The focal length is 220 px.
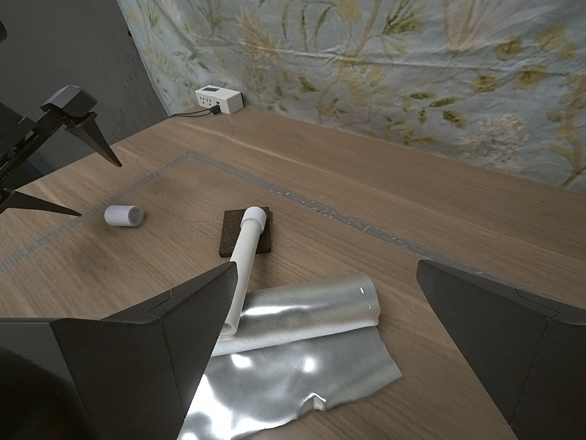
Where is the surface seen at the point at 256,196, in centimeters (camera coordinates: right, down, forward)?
(-6.9, -4.3, 41.4)

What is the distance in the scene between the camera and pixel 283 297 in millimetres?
231

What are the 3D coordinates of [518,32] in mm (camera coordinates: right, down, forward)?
(291, -242, 287)

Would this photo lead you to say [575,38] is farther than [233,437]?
Yes

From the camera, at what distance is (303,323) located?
0.22 meters

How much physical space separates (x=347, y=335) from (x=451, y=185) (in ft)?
1.13

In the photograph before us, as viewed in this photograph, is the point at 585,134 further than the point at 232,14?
No

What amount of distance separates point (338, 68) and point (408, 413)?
1.689ft

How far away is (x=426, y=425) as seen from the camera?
7.90 inches

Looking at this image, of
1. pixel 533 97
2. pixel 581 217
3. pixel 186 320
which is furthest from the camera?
pixel 581 217

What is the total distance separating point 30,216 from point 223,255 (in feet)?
1.27

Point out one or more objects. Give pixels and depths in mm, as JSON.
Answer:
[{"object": "white power strip", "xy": [231, 101], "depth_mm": 637}, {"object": "short white hollow cylinder", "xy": [112, 212], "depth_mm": 355}]

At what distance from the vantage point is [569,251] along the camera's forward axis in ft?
1.02

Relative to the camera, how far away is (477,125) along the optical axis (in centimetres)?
39.1

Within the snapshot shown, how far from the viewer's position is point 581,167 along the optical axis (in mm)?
363

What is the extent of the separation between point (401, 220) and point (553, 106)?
26.4cm

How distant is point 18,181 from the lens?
1252 millimetres

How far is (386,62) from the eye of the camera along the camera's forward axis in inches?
14.79
